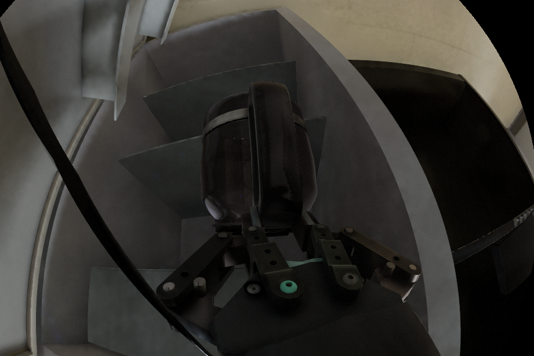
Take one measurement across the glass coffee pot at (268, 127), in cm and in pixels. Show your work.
True size ≈ 12.8 cm
Edges: (200, 162), (312, 156)
Apparent size = √((312 − 200)² + (162 − 156)²) = 112 px
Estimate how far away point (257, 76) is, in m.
0.437
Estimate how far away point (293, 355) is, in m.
0.036
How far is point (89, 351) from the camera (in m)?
0.185
